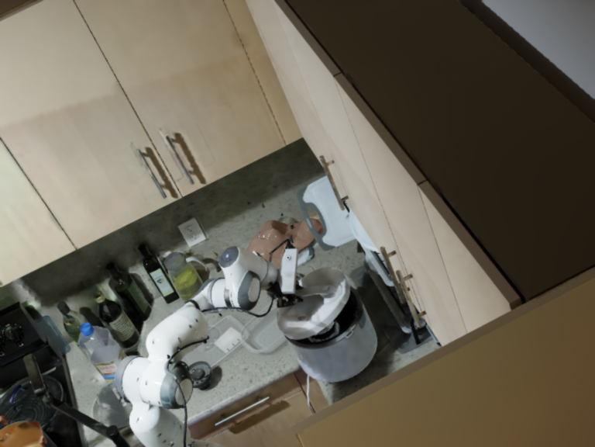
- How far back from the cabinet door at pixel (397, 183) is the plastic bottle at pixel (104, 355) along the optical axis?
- Roughly 1.52 m.
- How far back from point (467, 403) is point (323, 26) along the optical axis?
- Roughly 0.76 m.
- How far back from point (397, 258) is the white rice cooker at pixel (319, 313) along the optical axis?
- Roughly 0.59 m.
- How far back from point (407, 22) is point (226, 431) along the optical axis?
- Roughly 1.39 m.
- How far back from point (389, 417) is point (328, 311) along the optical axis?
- Roughly 1.61 m.
